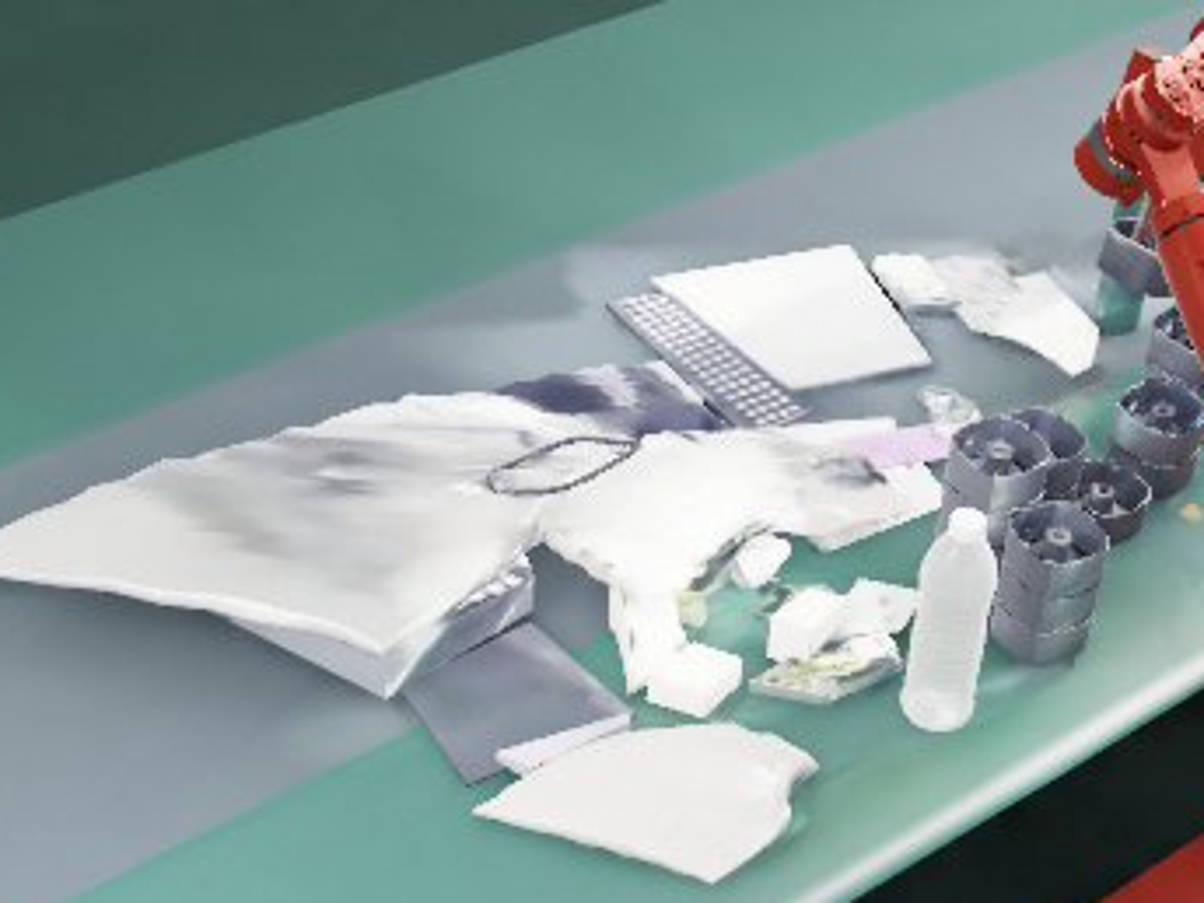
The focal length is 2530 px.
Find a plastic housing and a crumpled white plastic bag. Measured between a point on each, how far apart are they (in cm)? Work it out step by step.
Plastic housing: pixel (1013, 467), depth ≈ 234.4 cm
Crumpled white plastic bag: pixel (670, 530), depth ≈ 232.6 cm
Gap in the image plane ≈ 32.1 cm
Depth gap = 234.4 − 232.6 = 1.8 cm
Distance = √(gap in the image plane² + depth gap²) = √(32.1² + 1.8²) = 32.2 cm
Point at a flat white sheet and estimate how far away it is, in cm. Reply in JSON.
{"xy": [687, 799], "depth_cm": 214.5}
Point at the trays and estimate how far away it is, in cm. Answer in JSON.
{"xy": [453, 638], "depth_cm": 226.6}
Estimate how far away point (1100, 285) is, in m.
2.752
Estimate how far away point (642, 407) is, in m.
2.529
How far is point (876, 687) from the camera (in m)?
2.311
